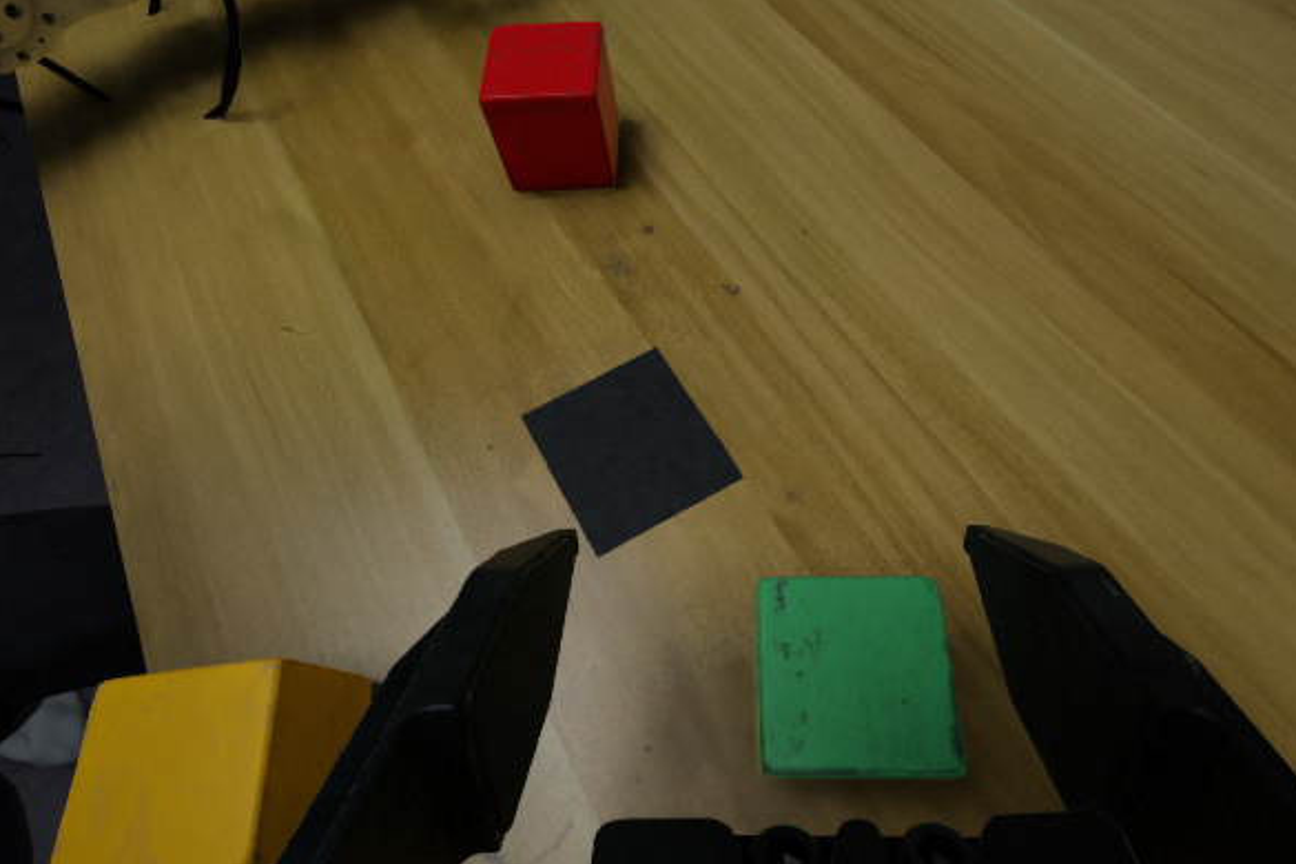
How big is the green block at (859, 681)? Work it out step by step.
Actual span ≈ 4.0 cm
Edge pixels: (859, 576), (859, 777)
Span in the image = 777 − 576 = 201 px
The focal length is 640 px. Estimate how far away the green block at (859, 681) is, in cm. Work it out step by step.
Depth = focal length × actual span / span in the image = 640 × 4.0 / 201 = 12.7 cm
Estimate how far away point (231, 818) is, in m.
0.126
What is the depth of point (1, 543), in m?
0.310
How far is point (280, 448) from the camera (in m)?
0.208
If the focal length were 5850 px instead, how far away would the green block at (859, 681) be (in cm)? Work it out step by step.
Depth = focal length × actual span / span in the image = 5850 × 4.0 / 201 = 116.4 cm
